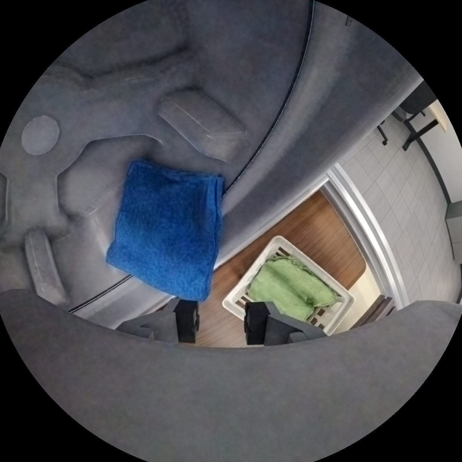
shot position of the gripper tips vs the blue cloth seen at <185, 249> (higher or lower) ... lower
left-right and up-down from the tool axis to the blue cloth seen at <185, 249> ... 2.9 cm to the left / 2.9 cm up
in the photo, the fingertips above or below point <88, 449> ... above
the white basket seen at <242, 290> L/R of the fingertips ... right
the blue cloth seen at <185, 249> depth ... 12.7 cm
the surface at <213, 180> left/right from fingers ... 0.5 cm to the left
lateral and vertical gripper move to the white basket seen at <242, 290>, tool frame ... 2.5 cm to the right / 4.1 cm down
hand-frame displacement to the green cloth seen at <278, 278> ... 7.6 cm to the right / 2.7 cm down / 13.4 cm forward
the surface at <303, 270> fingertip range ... 14.0 cm
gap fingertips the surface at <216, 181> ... 8.4 cm
